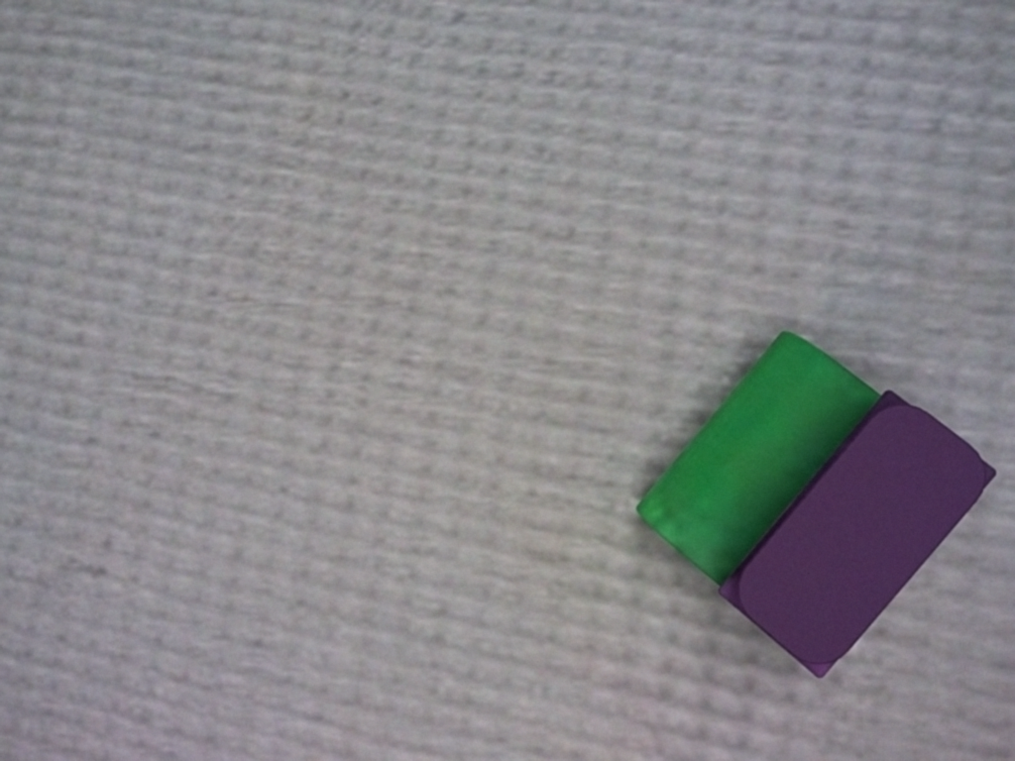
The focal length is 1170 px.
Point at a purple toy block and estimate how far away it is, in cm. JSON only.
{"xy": [851, 514], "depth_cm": 25.2}
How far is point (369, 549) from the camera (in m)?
0.355
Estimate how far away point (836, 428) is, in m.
0.292
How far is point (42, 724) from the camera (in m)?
0.372
